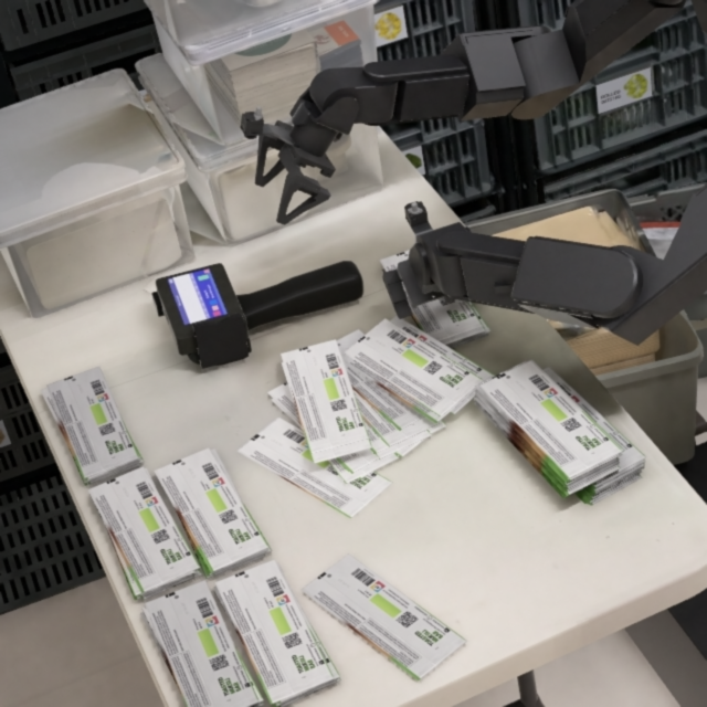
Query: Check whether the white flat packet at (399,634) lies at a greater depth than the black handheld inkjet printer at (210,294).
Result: no
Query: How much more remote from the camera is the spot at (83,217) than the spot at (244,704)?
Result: roughly 0.54 m
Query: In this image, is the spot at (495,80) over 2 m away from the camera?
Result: yes
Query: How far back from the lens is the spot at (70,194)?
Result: roughly 2.71 m
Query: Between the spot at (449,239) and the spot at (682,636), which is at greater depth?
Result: the spot at (682,636)
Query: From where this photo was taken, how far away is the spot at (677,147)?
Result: roughly 3.71 m
